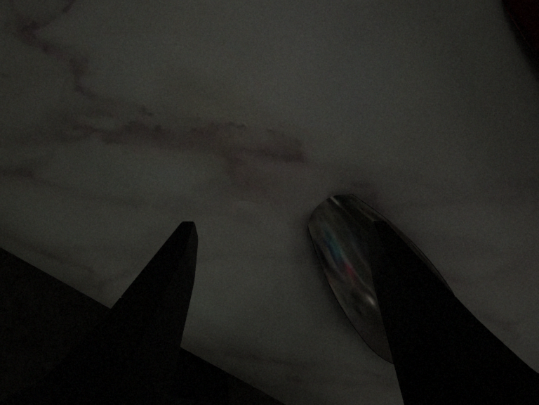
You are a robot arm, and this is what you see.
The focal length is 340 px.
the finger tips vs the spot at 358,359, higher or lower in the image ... Higher.
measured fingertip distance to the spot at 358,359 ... 13 inches.
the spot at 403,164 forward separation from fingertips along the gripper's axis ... 8 inches.
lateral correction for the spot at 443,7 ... Right.
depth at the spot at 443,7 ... 14 inches.
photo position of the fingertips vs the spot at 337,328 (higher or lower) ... Higher.
